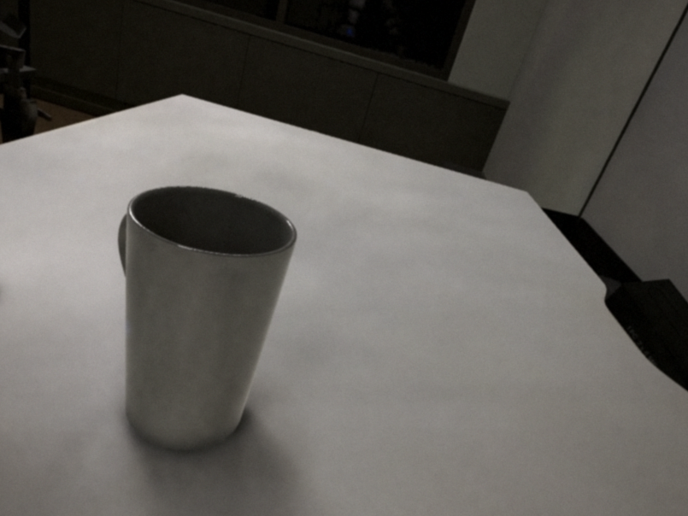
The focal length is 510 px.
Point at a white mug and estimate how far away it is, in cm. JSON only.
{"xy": [176, 353], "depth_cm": 24.8}
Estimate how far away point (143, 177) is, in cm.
63.1
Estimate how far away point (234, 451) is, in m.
0.291
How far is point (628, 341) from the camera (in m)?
0.559
